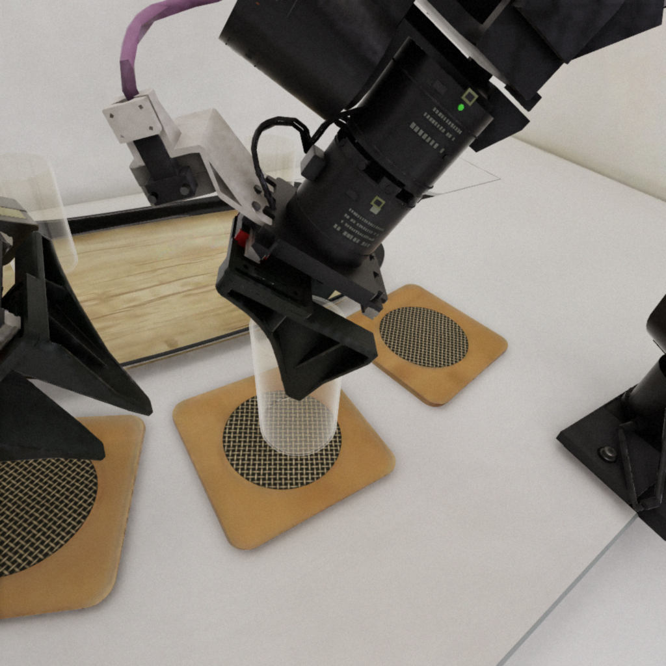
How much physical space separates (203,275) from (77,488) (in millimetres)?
284

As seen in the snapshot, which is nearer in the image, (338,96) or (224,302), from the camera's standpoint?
(338,96)

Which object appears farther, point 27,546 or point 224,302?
point 224,302

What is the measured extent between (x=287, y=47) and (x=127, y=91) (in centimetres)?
7.4

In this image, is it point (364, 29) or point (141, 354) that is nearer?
point (364, 29)

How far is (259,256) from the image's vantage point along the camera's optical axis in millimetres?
232

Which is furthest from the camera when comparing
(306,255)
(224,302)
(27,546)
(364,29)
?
(224,302)

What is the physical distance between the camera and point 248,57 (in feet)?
0.65

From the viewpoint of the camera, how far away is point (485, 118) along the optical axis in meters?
0.21

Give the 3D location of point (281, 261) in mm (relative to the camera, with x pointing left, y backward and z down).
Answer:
(29, -260, -40)

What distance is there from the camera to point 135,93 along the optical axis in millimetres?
202

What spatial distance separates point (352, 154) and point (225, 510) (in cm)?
26.2

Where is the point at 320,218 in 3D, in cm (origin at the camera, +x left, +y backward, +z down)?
(0.7, -24.3, -6.1)

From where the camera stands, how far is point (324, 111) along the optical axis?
0.21 m

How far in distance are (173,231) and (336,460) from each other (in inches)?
15.88

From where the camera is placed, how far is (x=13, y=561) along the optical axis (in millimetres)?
296

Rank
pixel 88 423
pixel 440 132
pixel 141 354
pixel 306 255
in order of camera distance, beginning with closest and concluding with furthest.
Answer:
pixel 440 132, pixel 306 255, pixel 88 423, pixel 141 354

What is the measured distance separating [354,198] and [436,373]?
0.919 feet

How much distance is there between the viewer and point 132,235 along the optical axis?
0.60 m

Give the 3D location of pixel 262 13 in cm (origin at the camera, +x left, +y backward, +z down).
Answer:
(2.7, -17.7, -12.4)

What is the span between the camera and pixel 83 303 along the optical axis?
49.0 centimetres

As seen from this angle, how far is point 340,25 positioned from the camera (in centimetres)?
18.3

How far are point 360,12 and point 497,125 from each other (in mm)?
93
